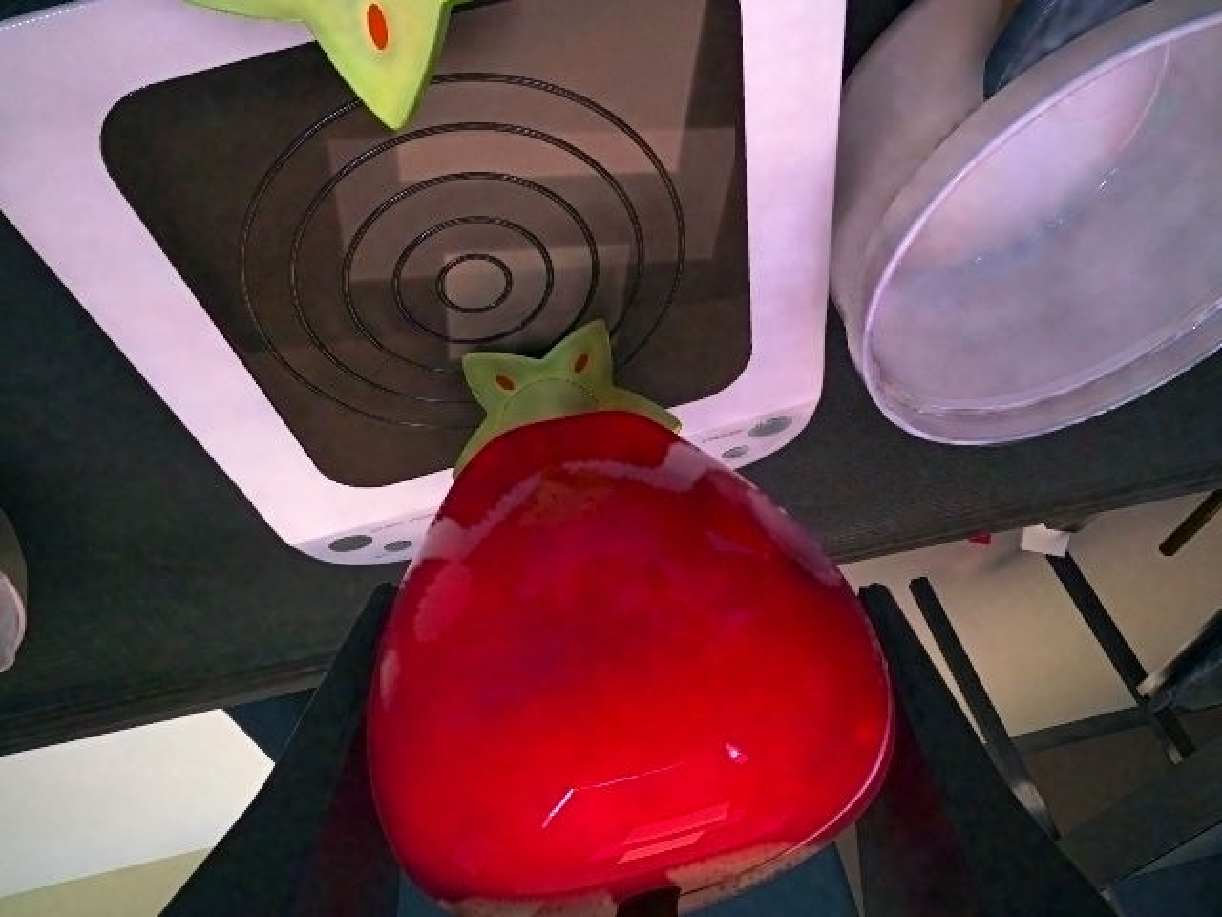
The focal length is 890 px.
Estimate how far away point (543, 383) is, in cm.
19.5
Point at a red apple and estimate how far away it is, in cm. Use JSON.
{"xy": [581, 715], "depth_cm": 7.1}
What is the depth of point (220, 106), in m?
0.148
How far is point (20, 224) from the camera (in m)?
0.156
